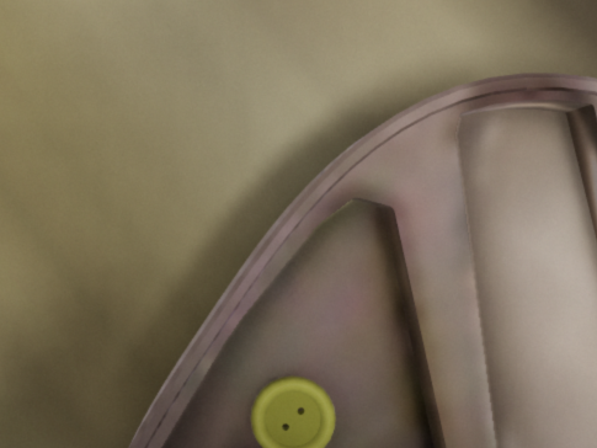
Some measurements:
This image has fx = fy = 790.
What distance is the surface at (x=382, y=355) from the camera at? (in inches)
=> 4.4 in
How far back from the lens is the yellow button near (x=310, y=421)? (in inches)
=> 4.3 in
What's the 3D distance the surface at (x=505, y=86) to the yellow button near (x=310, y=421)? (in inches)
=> 2.0 in
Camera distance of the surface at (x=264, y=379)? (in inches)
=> 4.3 in
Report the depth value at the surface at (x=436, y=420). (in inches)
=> 4.1 in
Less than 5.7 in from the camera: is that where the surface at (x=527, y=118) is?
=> Yes
